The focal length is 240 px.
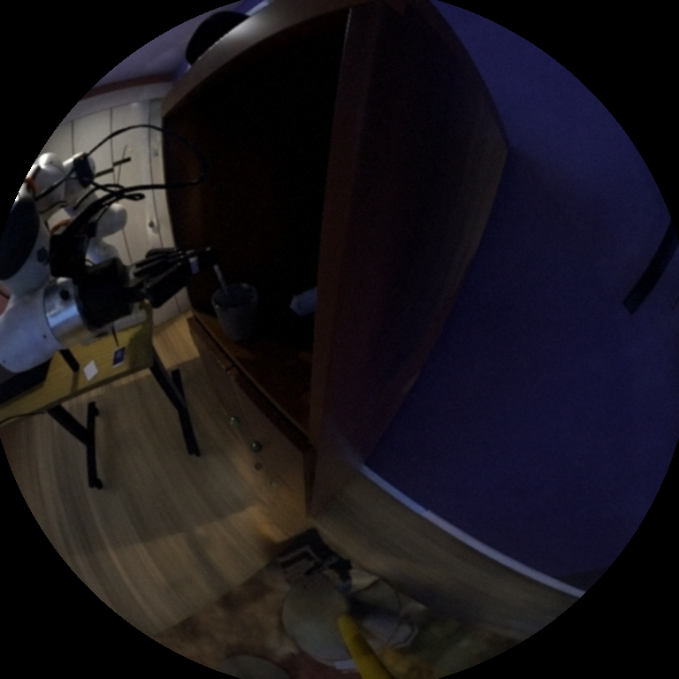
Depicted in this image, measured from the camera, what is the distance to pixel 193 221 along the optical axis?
0.312m

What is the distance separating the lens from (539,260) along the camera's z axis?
12.68 inches

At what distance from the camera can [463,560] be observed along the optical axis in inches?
32.31

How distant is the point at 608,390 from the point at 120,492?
212.3 cm

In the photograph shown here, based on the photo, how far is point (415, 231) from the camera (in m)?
0.151

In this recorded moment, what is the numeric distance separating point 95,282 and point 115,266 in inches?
1.14

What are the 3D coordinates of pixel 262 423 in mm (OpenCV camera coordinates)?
(-115, 125, 335)

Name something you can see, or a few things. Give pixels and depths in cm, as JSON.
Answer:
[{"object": "barrier post", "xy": [366, 614], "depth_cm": 59.2}]

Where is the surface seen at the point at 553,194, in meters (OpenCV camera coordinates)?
(0.365, -0.247, 0.245)

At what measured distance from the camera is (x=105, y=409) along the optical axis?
1166 mm

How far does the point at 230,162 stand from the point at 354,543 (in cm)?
148.7

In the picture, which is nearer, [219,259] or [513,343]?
[219,259]

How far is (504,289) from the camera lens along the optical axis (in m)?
0.399

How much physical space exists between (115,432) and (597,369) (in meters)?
2.288

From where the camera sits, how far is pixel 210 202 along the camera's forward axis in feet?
1.038

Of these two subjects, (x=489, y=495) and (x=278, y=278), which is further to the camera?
(x=489, y=495)

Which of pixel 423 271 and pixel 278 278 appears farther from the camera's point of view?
pixel 278 278

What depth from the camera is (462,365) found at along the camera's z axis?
1.795 feet
